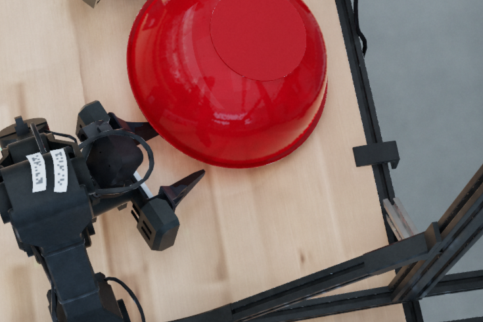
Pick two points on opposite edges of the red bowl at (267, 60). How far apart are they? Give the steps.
Actual span ≈ 23.7 cm
Edges: (126, 68), (327, 68)
Span in the image = 327 - 126 = 201 px
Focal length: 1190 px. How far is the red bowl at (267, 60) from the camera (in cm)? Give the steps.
Distance = focal length · actual span / span in the image = 1190 · 23.7 / 201 = 140.3 cm
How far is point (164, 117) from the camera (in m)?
1.386
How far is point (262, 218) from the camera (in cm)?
142.8
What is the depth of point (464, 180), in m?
2.368
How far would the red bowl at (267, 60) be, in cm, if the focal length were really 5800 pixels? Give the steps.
Distance = focal length · actual span / span in the image = 5800 · 23.7 / 201 = 683.9 cm
